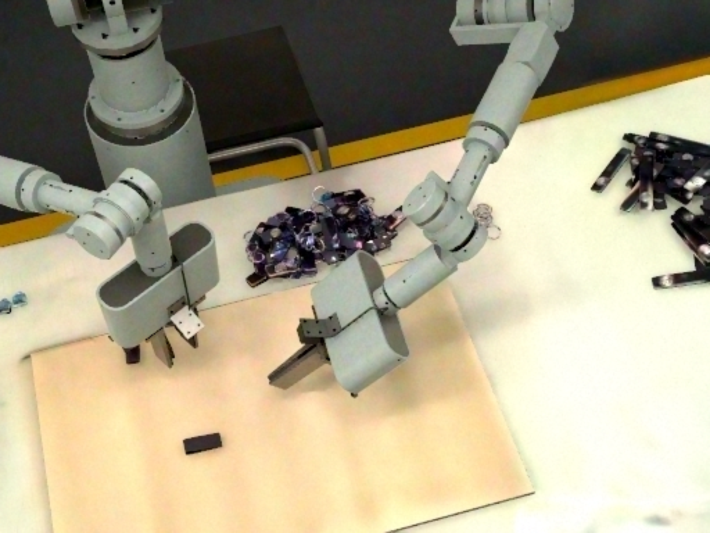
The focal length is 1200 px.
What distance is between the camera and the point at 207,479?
1.485 meters

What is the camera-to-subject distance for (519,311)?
1.622m

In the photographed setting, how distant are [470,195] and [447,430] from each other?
0.325 meters

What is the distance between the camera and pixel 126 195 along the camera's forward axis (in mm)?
1258

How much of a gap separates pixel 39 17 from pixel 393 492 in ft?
6.813

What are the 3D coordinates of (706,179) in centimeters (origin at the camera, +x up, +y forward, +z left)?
(12.3, 170.1, -50.0)

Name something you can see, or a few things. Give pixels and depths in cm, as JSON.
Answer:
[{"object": "dark strap clip", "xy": [278, 236], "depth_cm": 166.6}, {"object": "black strap", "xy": [689, 185], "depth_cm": 169.7}]

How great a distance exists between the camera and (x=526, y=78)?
1.421 m

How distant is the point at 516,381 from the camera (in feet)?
5.115

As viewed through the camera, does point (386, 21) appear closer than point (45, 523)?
No

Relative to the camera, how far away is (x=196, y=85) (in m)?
2.305

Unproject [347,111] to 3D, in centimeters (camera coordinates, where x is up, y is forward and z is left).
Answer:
(37.2, 287.9, 1.8)

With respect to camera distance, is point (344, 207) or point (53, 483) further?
point (344, 207)

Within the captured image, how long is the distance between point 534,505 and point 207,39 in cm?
190.3

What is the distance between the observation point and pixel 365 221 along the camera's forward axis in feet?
5.444

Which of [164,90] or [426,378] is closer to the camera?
[426,378]

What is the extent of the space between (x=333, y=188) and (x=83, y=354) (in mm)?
435

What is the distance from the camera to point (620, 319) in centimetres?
160.8
